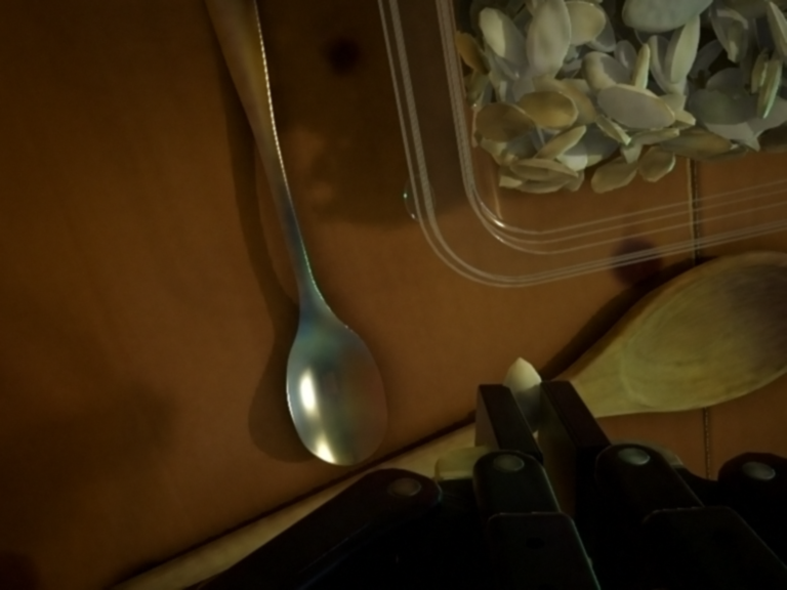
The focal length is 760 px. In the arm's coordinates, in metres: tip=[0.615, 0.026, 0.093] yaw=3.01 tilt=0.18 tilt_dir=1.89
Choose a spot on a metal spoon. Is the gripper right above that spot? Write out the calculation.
Metal spoon: pixel (330, 357)
Where the gripper would land: (450, 266)
Error right in the picture ≈ -0.042 m
Error up in the picture ≈ -0.031 m
Picture right, in the arm's axes = (cos(yaw), sin(yaw)) = (cos(3.01), sin(3.01)) = (-0.991, 0.131)
Picture up, in the arm's axes = (-sin(yaw), cos(yaw)) = (-0.131, -0.991)
Move = error right · picture right + error up · picture up = -0.042 · (-0.991, 0.131) + (-0.031) · (-0.131, -0.991) = (0.046, 0.025) m
Goal = tip + move = (0.615, 0.026) + (0.046, 0.025) = (0.661, 0.051) m
Length of the move = √(0.046² + 0.025²) = 0.052 m
Lined up (within 0.02 m)? 0.052 ≥ 0.02, so no
